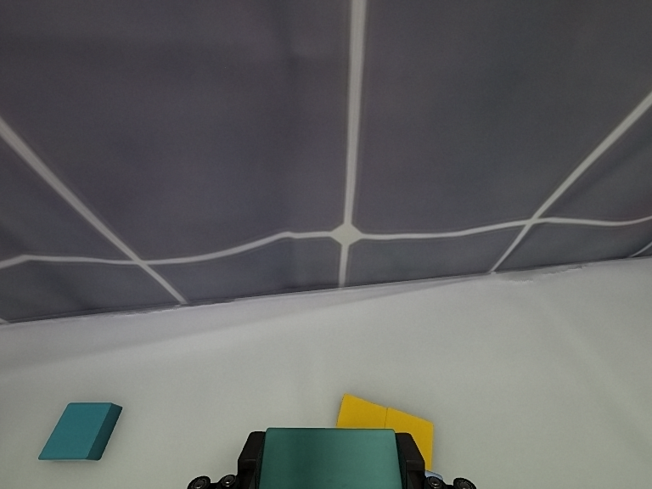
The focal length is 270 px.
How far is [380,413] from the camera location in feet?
0.59

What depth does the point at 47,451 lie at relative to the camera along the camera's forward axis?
165 mm

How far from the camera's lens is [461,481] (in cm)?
9.6

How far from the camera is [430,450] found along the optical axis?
16.6cm

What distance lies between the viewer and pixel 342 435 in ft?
0.40

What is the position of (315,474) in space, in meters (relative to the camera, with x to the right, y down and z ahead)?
(-0.004, 0.098, 0.113)

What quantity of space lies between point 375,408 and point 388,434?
0.06 meters

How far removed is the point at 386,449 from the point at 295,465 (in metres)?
0.04

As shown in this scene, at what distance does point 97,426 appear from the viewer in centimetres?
17.3

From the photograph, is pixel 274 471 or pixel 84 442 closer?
pixel 274 471

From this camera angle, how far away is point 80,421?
6.90 inches

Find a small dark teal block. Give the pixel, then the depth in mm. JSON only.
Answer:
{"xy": [77, 421], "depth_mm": 175}

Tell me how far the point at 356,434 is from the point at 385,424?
6.6 cm

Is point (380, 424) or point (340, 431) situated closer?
point (340, 431)

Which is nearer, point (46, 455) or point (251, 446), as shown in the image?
point (251, 446)

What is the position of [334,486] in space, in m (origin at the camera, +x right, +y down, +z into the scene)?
(0.003, 0.100, 0.111)

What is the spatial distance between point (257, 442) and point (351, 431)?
42 millimetres

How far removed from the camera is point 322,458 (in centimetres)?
11.6
